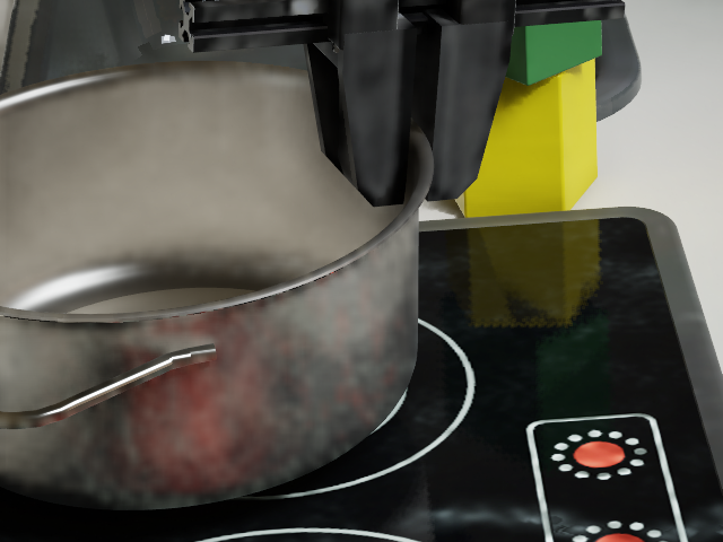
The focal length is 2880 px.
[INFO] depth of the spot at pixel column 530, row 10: 62.2 cm.
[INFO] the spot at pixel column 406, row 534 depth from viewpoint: 59.2 cm.
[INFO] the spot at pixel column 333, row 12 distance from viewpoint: 60.2 cm.
